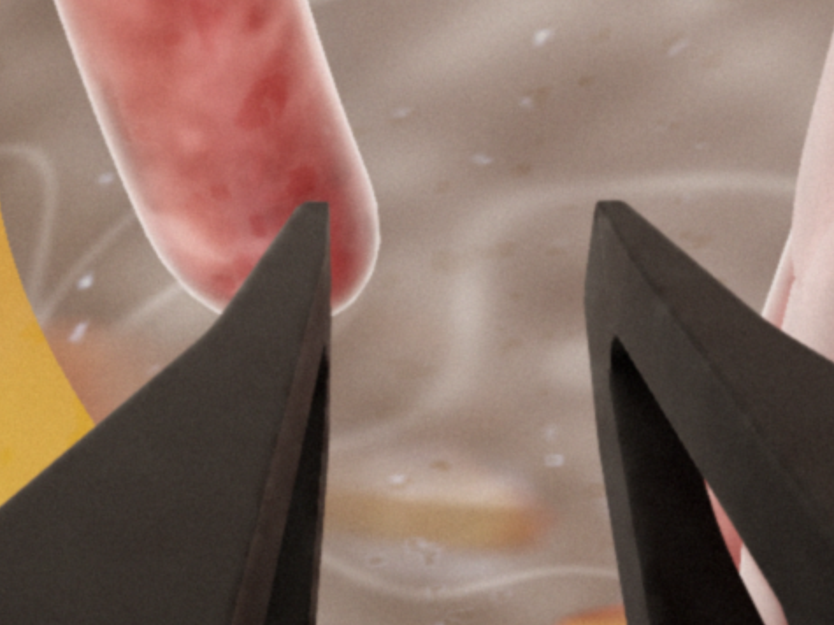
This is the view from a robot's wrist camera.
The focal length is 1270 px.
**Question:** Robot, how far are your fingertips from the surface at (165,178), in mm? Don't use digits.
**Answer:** Fifty-five millimetres

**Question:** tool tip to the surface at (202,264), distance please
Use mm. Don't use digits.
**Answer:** Fifty-eight millimetres

